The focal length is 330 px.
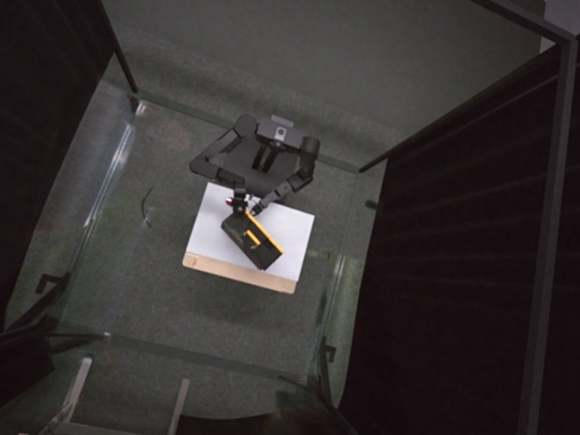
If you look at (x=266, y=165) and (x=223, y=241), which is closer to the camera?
(x=223, y=241)

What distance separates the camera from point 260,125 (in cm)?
189.2

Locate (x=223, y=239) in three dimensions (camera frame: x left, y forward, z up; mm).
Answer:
(461, 2274, -154)

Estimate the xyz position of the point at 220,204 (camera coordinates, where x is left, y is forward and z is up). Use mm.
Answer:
(482, 2304, 92)

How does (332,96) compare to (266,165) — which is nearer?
(266,165)

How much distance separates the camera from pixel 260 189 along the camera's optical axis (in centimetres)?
290.6

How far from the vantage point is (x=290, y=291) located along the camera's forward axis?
235.0 centimetres

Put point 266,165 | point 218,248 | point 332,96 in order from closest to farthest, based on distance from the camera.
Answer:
point 218,248 < point 266,165 < point 332,96

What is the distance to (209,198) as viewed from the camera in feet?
7.514

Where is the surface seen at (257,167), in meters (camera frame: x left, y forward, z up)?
(0.283, 2.846, 0.433)

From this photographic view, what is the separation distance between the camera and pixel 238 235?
6.525 feet

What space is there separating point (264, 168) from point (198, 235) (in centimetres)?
88.7

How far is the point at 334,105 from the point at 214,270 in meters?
2.211

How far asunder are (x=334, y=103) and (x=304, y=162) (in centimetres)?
168.1

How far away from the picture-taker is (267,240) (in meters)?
2.035

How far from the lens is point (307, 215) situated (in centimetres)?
244.1

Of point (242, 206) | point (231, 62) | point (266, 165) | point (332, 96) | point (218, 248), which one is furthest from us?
point (332, 96)

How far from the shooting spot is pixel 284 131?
6.297ft

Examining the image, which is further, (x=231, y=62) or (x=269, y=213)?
(x=231, y=62)

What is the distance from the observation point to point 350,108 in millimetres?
3517

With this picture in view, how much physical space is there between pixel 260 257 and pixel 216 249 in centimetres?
41.1

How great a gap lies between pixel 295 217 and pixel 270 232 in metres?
0.217

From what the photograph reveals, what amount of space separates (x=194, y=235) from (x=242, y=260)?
364 millimetres
